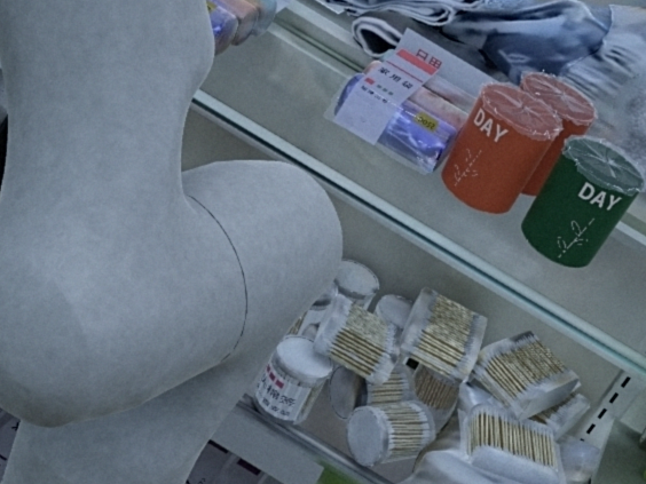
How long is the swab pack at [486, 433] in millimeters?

I'd guess 117 millimetres.

